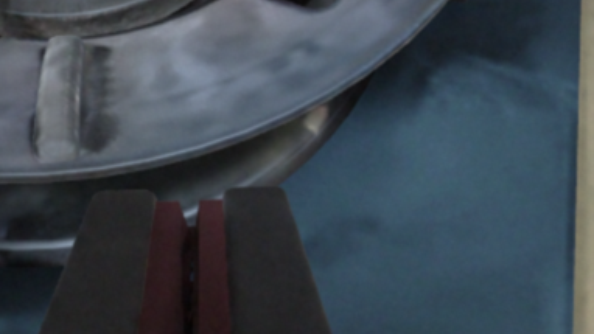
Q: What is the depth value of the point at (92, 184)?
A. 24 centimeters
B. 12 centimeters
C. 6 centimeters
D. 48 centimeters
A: A. 24 centimeters
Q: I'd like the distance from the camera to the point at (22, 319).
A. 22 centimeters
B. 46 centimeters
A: A. 22 centimeters
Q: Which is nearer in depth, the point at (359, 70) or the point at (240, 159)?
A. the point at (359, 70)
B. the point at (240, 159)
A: A. the point at (359, 70)
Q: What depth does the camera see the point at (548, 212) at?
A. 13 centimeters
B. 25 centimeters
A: B. 25 centimeters
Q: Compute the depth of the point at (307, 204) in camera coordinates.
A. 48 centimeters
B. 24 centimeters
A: B. 24 centimeters
